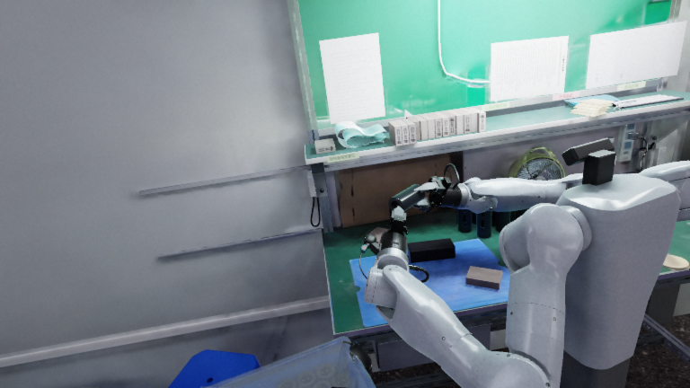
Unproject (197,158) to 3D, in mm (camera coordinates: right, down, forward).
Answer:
(-586, -141, 1539)

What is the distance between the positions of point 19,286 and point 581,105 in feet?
7.78

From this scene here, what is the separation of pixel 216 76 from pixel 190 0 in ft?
0.85

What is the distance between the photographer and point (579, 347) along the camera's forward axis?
2.914 ft

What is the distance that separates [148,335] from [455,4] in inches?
74.20

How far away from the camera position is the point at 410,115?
4.628 ft

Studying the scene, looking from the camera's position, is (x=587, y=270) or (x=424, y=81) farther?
(x=424, y=81)

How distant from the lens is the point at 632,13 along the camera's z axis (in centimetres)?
145.3

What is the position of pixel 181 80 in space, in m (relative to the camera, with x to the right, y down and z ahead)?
(-0.603, -0.418, 1.428)

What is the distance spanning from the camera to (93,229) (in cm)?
159.9

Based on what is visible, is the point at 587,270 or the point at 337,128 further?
the point at 337,128

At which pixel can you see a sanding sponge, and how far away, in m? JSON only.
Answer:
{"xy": [393, 138], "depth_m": 1.327}

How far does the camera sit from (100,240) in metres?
1.62

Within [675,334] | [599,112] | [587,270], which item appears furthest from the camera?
[675,334]

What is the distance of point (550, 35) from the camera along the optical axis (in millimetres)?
1449

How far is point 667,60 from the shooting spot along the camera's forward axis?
1530 millimetres

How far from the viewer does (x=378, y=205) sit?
5.422ft

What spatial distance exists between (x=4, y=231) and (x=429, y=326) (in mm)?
1748
